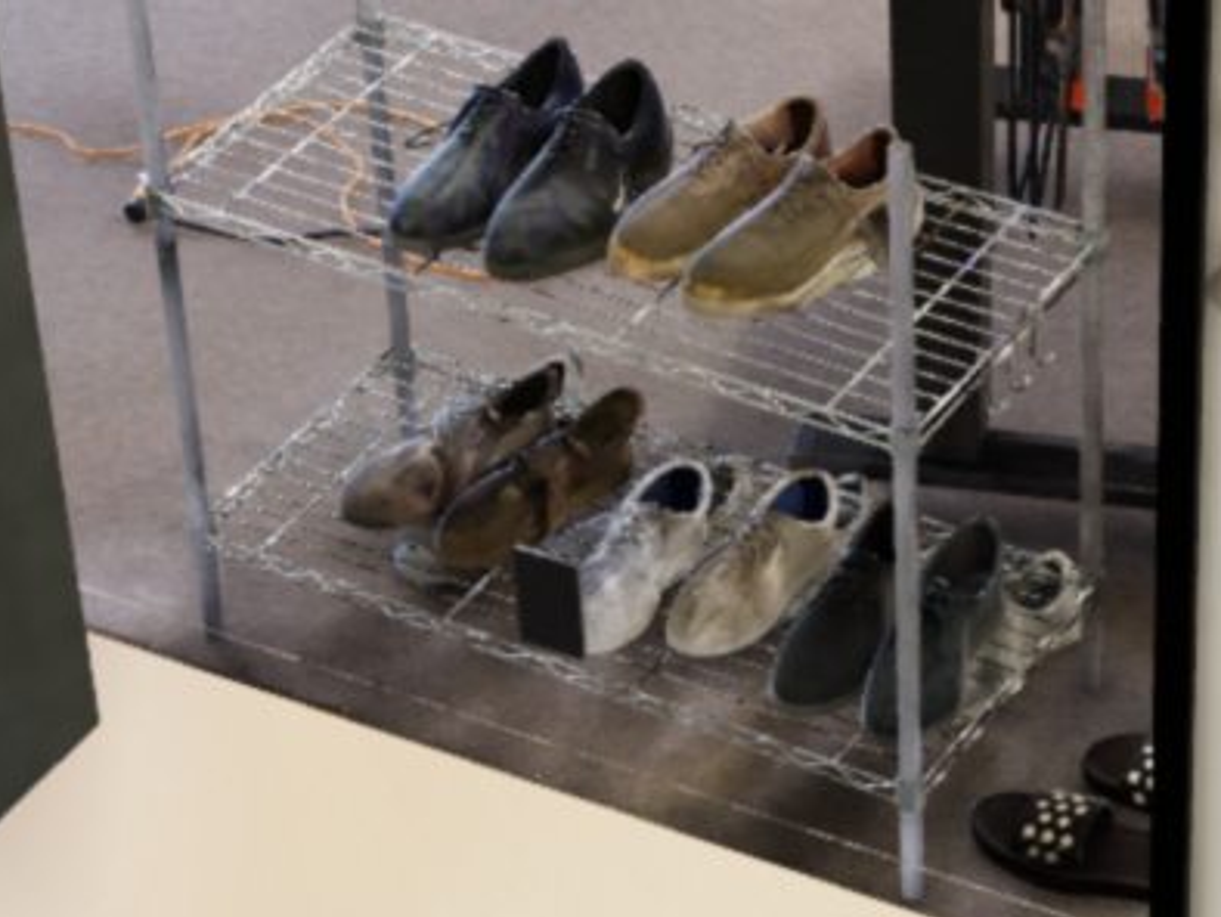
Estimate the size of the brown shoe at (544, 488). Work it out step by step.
Physical size ≈ 26.9 cm
Edges: (441, 560), (641, 421)
Size in the image = √((641 − 441)² + (560 − 421)²) = 244 px
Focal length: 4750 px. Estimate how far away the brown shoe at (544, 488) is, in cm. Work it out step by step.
Depth = focal length × physical size / size in the image = 4750 × 26.9 / 244 = 523.7 cm
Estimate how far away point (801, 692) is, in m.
4.82
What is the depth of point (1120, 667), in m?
5.12
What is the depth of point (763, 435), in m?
5.50
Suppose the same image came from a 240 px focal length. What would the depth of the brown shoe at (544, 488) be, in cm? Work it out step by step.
Depth = focal length × physical size / size in the image = 240 × 26.9 / 244 = 26.5 cm
